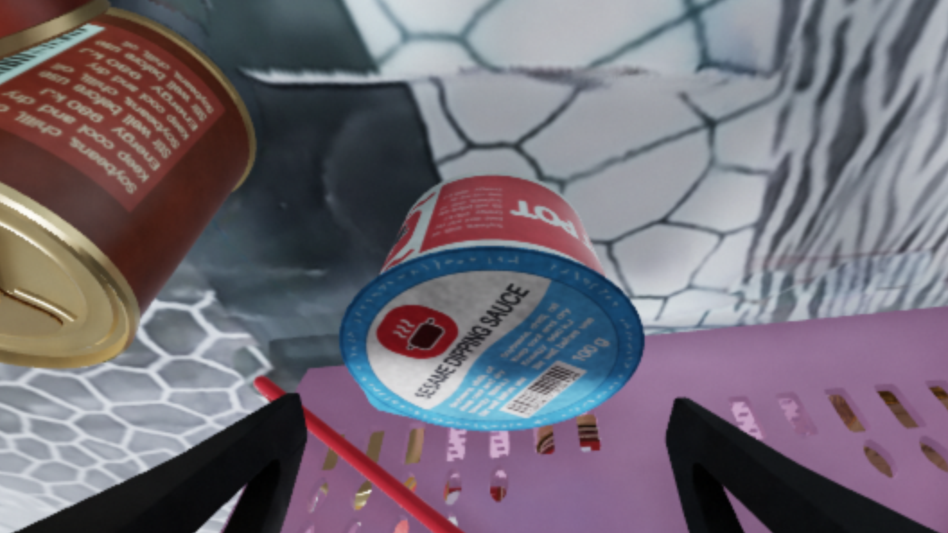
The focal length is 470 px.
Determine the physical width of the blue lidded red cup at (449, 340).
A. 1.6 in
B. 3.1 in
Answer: B
